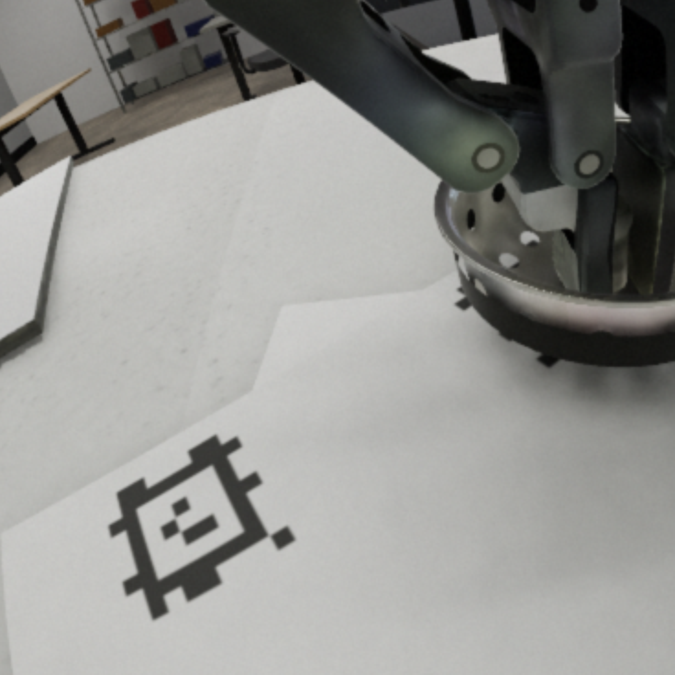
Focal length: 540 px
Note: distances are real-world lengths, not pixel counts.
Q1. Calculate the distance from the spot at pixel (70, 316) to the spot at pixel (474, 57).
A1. About 0.29 m

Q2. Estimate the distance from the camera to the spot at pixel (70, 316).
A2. About 0.21 m

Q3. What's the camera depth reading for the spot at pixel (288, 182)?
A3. About 0.24 m

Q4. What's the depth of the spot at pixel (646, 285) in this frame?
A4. About 0.11 m

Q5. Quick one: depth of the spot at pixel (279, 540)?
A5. About 0.10 m

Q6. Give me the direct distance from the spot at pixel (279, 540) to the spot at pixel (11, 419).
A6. About 0.12 m

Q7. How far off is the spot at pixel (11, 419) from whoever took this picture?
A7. About 0.17 m

